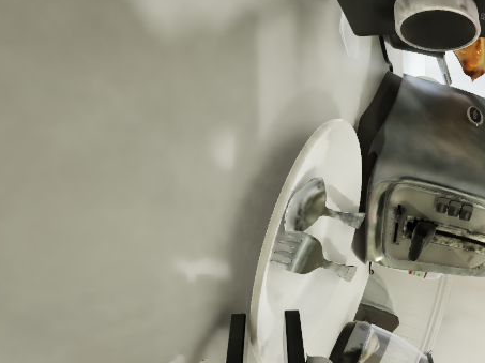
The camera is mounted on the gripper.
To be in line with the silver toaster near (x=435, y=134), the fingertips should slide 16 centimetres to the right.
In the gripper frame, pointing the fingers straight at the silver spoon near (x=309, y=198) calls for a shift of 3 centimetres to the right and 4 centimetres up.
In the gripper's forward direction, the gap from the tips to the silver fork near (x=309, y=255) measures 6 centimetres.
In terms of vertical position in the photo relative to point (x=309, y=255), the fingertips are further down.
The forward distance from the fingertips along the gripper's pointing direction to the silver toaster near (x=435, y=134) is 15 centimetres.
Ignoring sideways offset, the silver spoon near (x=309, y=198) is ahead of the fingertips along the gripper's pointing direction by 6 centimetres.
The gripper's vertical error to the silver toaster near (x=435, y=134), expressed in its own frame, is 7 centimetres up.
